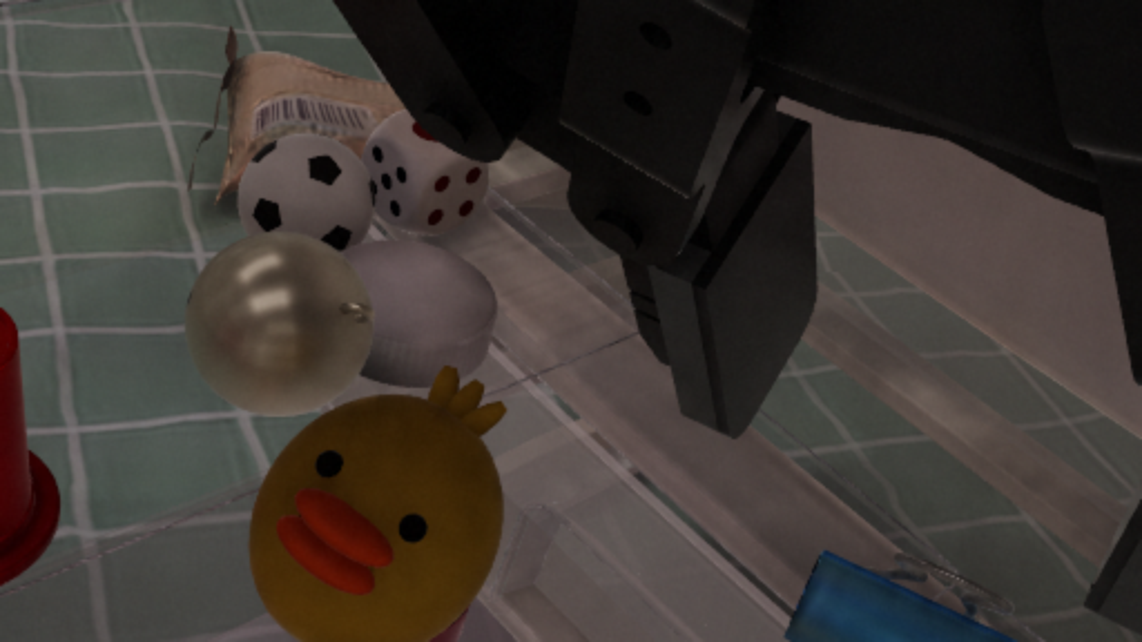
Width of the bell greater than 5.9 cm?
No
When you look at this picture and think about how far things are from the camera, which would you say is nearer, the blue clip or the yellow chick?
The yellow chick
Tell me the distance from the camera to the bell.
20.9 cm
